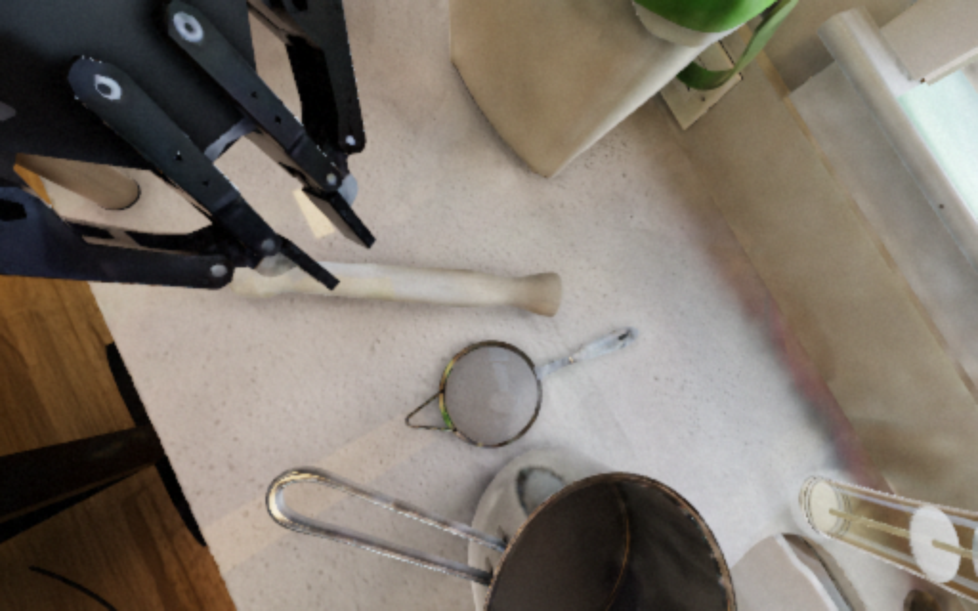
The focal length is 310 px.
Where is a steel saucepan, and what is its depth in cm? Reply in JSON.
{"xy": [600, 529], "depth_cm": 29.0}
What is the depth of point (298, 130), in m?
0.113
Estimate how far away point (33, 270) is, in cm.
8.1
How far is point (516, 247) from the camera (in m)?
0.334
